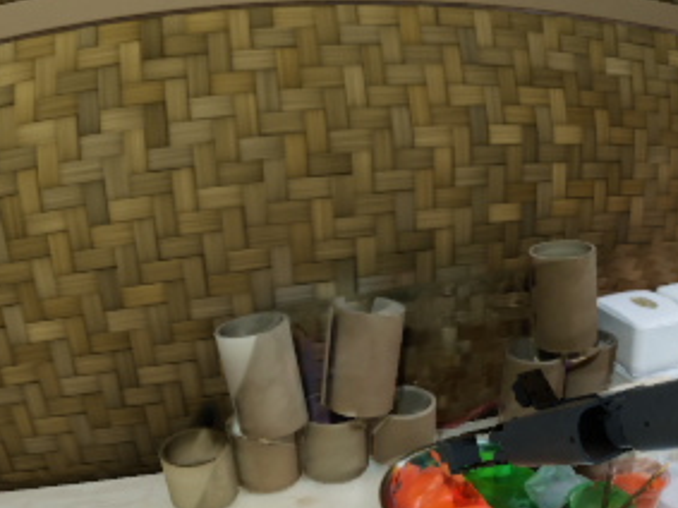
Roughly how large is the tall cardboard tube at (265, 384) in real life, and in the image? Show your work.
Real size ~ 15.7 cm
Endpoints: (248, 316), (279, 438)
Size in the image = sqrt((279 - 248)**2 + (438 - 316)**2) = 126 px
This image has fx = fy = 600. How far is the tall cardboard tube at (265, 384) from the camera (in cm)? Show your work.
Distance from the camera = focal length * real size / size in the image = 600 * 15.7 / 126 = 74.8 cm
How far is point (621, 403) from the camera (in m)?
0.391
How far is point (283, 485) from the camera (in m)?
0.745
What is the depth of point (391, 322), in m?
0.711
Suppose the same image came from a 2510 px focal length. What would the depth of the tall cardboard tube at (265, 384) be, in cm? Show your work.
Distance from the camera = focal length * real size / size in the image = 2510 * 15.7 / 126 = 312.8 cm
